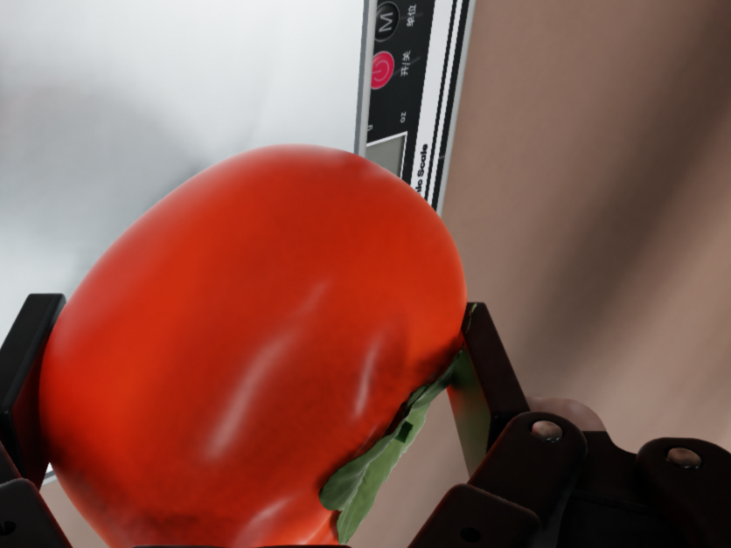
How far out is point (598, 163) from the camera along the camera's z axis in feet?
1.271

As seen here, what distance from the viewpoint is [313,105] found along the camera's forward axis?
0.216m

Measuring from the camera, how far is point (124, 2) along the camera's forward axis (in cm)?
17.0

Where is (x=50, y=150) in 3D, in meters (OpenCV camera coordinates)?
(-0.069, -0.027, 0.176)

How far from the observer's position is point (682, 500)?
11.4 cm

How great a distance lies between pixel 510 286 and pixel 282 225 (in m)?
0.272

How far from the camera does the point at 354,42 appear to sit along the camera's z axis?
0.215 m

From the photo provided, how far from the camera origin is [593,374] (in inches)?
19.57

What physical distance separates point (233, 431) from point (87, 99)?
90 millimetres

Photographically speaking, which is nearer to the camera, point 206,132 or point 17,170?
point 17,170

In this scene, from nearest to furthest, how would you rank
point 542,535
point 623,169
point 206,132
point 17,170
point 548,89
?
point 542,535 < point 17,170 < point 206,132 < point 548,89 < point 623,169

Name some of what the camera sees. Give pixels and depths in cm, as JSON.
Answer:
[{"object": "red tomato", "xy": [274, 368], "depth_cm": 12.6}]

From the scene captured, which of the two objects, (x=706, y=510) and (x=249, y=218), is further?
(x=249, y=218)

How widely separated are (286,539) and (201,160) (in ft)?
0.332

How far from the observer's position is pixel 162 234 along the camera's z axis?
0.453 ft

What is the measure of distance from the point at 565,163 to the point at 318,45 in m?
0.190

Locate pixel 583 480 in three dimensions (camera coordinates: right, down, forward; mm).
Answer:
(32, 30, 124)

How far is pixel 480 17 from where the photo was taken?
11.58 inches
